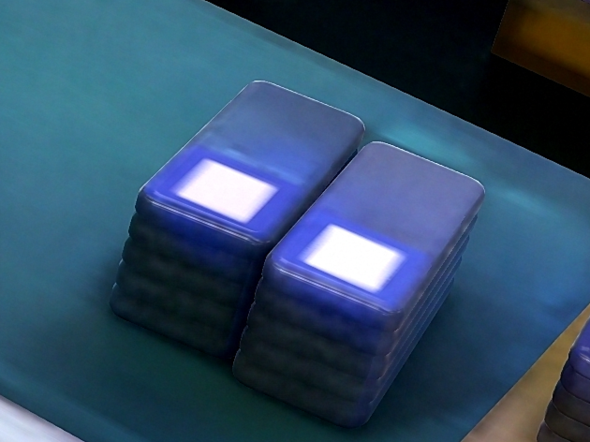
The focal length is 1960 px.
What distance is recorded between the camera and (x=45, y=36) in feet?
3.097

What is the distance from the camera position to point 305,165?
30.33 inches

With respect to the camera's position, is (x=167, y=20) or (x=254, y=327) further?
(x=167, y=20)

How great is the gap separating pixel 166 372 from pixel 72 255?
80mm

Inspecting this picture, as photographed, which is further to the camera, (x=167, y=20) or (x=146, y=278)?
(x=167, y=20)

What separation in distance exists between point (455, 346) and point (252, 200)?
11.5cm

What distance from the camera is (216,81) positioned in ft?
3.129

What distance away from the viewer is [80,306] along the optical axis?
735 mm

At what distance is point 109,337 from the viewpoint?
722mm

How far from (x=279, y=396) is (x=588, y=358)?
11.3 cm

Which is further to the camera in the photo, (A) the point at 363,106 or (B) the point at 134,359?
(A) the point at 363,106

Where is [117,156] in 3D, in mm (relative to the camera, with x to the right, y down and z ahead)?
(-77, -28, 853)

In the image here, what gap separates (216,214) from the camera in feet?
2.342

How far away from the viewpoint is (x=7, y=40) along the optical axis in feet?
3.042

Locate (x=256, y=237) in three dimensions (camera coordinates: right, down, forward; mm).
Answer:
(-14, 6, 708)

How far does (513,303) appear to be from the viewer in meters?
0.835

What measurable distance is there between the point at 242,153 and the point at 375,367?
4.46 inches
